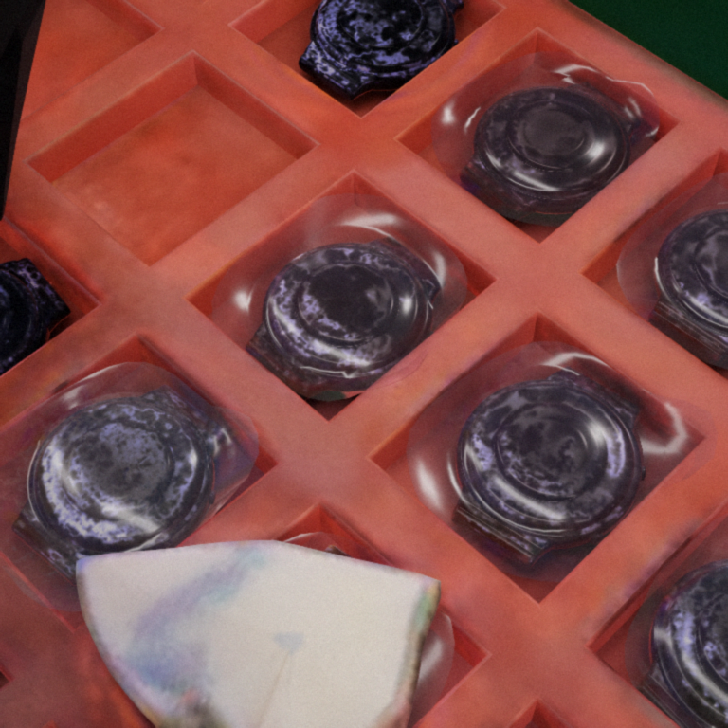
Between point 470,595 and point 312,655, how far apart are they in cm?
4.1

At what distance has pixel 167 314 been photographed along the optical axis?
0.349 m

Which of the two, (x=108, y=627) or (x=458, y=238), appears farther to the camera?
(x=458, y=238)

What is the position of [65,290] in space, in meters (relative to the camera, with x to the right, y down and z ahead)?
(-0.085, -0.021, 0.366)

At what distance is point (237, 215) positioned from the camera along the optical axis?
1.205 feet

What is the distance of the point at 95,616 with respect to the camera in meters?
0.289

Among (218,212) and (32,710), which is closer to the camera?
(32,710)

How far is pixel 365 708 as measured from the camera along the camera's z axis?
11.17 inches

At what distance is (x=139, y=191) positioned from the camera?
39.1 centimetres

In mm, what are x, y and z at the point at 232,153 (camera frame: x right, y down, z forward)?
(-41, -66, 399)

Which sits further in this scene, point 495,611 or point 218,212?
point 218,212

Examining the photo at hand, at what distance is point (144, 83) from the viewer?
39.7 cm

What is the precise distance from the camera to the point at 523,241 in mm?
361

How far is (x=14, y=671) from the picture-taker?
0.972 feet

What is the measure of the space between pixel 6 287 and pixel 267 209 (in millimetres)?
77

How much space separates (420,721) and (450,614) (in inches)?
1.04
